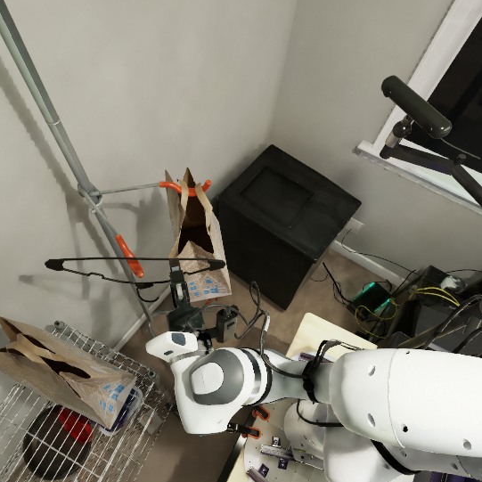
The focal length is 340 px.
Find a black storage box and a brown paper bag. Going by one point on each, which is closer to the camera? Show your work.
Black storage box: at (283, 233), depth ≈ 167.5 cm
Brown paper bag: at (77, 379), depth ≈ 85.3 cm
Depths: 85.3 < 167.5
Answer: brown paper bag
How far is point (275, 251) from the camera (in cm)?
180.2
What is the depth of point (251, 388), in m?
0.54
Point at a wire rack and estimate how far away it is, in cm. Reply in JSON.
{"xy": [163, 391], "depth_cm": 138.3}
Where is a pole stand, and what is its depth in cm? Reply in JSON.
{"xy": [5, 23], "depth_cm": 53.7}
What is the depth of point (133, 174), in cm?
126.6
